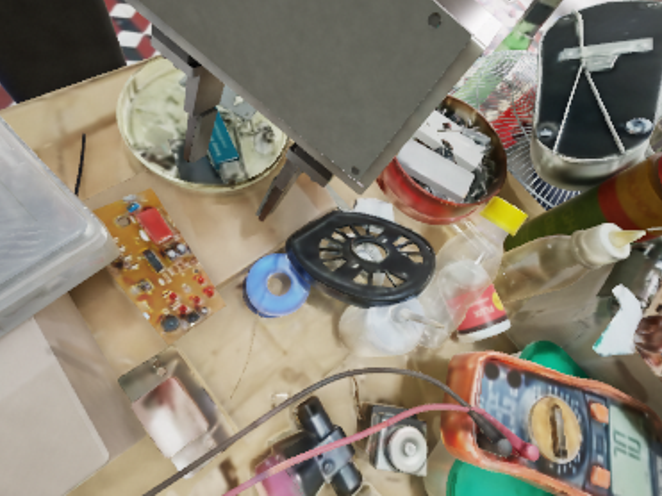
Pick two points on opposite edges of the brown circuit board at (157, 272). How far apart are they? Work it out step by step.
True size ≈ 12.0 cm
Endpoints: (112, 203), (193, 327)
Size in pixels = √((193 - 112)² + (327 - 203)²) = 148 px
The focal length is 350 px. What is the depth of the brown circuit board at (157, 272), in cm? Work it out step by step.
Distance = focal length × true size / size in pixels = 350 × 12.0 / 148 = 28.4 cm
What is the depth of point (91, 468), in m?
0.18
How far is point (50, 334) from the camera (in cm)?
20.2
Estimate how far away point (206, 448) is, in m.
0.24
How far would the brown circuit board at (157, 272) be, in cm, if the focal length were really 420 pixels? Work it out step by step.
Distance = focal length × true size / size in pixels = 420 × 12.0 / 148 = 34.1 cm
